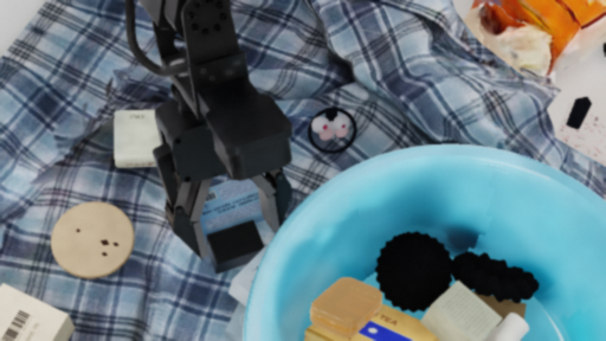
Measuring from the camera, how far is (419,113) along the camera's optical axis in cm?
71.2

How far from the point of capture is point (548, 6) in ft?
2.590

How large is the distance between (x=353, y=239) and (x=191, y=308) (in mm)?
152

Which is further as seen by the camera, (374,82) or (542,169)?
(374,82)

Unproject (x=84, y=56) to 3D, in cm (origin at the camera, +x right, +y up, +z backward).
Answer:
(-21.2, 11.1, -78.2)

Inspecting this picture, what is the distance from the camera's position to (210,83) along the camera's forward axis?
549 mm

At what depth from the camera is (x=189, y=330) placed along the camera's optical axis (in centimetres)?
68.2

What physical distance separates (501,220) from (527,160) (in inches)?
2.52

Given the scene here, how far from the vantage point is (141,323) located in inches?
26.69

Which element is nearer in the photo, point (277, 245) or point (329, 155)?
point (277, 245)

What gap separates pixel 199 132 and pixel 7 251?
22.5cm

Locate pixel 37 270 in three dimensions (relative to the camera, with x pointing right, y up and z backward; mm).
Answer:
(-228, -86, -688)

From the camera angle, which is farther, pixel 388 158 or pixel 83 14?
pixel 83 14

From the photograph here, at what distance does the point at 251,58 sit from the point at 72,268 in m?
0.266

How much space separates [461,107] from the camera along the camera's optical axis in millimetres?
685

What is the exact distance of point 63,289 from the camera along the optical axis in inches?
26.91

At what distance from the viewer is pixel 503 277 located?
68.4 cm
